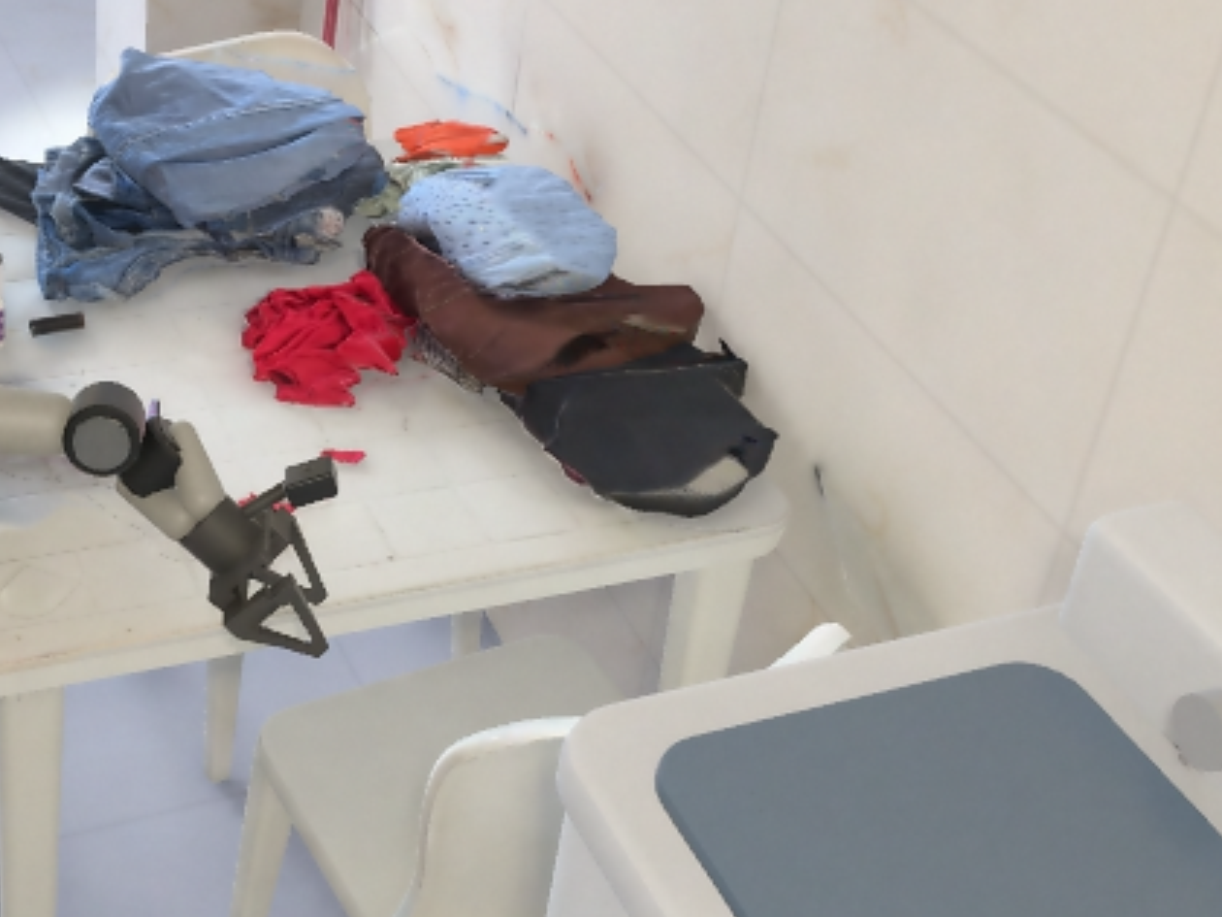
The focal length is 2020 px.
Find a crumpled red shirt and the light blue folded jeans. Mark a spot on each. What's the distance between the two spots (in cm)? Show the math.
Crumpled red shirt: at (341, 330), depth ≈ 216.5 cm
Light blue folded jeans: at (187, 132), depth ≈ 229.4 cm
Gap in the image plane ≈ 28.4 cm
Depth gap = 229.4 - 216.5 = 12.9 cm
Distance = √(gap in the image plane² + depth gap²) = √(28.4² + 12.9²) = 31.2 cm
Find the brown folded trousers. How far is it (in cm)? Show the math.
Pixel: (635, 330)
Edges: (378, 293), (659, 352)
Span in the image = √((659 - 378)² + (352 - 293)²) = 287 px
Real span ≈ 31.4 cm
Distance = focal length × real span / span in the image = 2020 × 31.4 / 287 = 221.0 cm
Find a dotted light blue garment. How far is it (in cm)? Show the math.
Pixel: (533, 213)
Edges: (398, 229), (616, 229)
Span in the image = 616 - 398 = 218 px
Real span ≈ 23.8 cm
Distance = focal length × real span / span in the image = 2020 × 23.8 / 218 = 220.5 cm
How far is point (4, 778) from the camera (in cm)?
187.9
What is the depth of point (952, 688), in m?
1.302
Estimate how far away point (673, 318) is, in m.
2.133
